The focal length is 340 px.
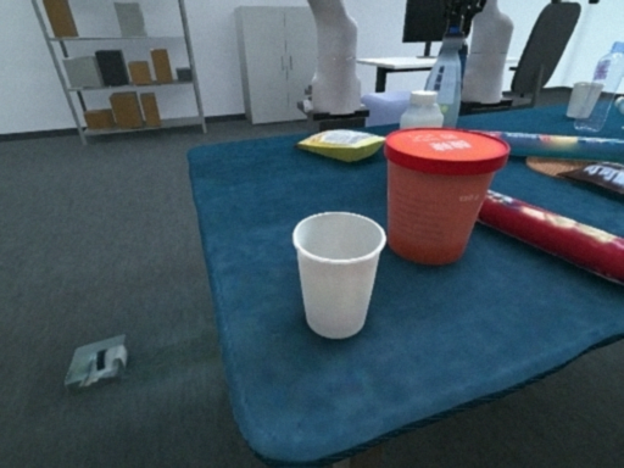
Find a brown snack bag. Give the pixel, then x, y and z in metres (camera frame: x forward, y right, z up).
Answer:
(613, 174), at (0.503, 0.449, 0.088)

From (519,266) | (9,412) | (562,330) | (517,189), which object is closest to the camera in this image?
(562,330)

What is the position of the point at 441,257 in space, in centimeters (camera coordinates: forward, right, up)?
(35.5, 13.6, -2.5)

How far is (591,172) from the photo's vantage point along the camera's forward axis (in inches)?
20.68

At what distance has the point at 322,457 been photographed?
20.6cm

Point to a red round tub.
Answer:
(422, 230)

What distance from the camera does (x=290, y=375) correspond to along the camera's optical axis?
247 millimetres

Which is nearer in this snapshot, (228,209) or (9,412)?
(228,209)

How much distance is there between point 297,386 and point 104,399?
1106 mm

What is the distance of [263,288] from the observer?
1.089 ft

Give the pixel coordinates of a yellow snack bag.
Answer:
(345, 146)

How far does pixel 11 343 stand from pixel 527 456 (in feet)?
5.651

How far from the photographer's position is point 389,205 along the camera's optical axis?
36.8 cm

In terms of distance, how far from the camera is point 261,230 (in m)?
0.428

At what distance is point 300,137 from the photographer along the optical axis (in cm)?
80.5

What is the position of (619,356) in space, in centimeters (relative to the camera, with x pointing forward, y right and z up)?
(116.0, 105.6, -42.0)

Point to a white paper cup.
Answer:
[339, 308]

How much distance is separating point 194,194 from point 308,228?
31.5 centimetres

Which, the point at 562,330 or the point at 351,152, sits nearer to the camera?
the point at 562,330

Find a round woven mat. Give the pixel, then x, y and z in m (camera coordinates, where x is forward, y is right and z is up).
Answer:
(551,166), at (0.601, 0.426, 0.120)

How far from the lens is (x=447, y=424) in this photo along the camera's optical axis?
96.7 cm

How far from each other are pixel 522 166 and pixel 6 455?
4.714ft
